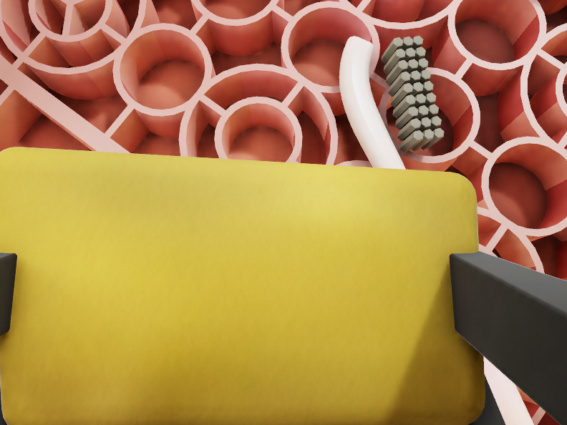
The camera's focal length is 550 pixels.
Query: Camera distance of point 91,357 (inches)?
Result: 2.8 inches
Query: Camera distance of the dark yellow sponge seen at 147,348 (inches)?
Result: 2.8 inches
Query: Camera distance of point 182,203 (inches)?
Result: 2.9 inches
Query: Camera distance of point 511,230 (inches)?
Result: 6.2 inches
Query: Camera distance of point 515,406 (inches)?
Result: 4.9 inches
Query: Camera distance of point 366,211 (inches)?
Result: 2.9 inches
